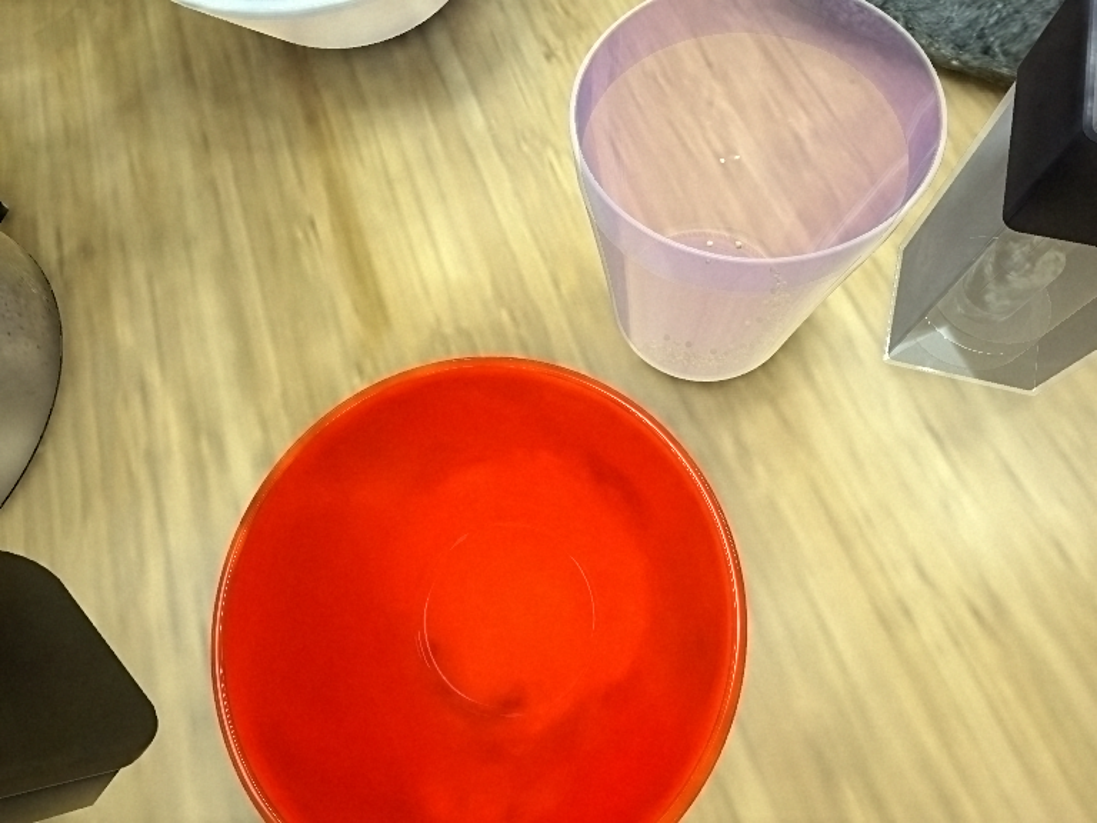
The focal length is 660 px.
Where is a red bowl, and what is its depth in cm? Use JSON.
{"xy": [539, 529], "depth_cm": 19.0}
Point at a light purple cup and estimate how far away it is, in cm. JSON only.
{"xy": [712, 132], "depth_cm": 18.5}
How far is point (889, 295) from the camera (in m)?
0.209
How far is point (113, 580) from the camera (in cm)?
19.9
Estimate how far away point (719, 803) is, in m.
0.166
